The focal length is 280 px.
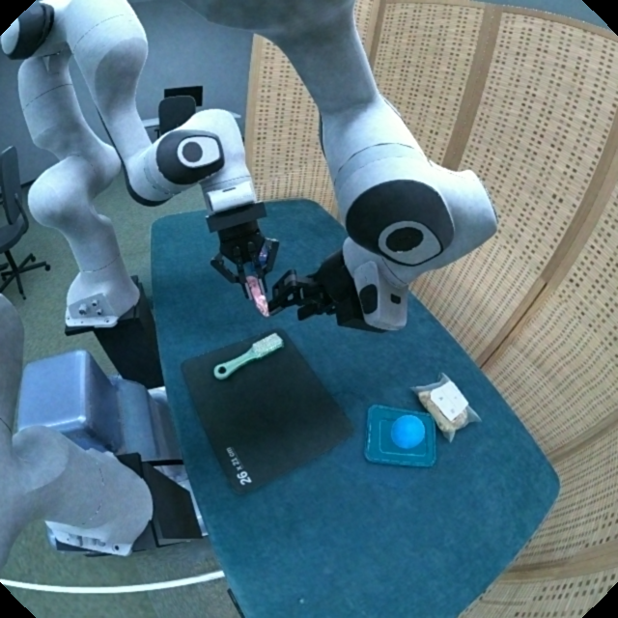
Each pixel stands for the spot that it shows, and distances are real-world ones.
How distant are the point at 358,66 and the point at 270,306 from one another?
1.122 feet

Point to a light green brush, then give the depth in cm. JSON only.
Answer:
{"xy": [267, 348], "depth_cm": 57.9}

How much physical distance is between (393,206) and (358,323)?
16.0 centimetres

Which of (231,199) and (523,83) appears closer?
(231,199)

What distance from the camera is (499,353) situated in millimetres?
782

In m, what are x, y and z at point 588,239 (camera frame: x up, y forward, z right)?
(0.173, 0.450, 0.701)

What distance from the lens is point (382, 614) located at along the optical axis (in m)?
0.25

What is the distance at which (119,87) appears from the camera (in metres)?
0.26

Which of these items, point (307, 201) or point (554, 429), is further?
point (307, 201)

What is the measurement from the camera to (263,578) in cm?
28.7

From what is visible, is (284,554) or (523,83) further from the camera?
(523,83)

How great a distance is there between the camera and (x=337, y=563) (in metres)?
0.32

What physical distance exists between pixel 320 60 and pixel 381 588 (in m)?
0.66

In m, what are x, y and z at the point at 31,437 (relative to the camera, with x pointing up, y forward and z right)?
(-0.133, 0.169, -0.285)

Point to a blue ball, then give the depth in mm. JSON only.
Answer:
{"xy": [412, 435], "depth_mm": 437}

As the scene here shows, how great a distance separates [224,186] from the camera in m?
0.41

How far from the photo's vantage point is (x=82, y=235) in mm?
423

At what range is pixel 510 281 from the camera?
0.70m

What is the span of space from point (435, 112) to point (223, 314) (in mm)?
928
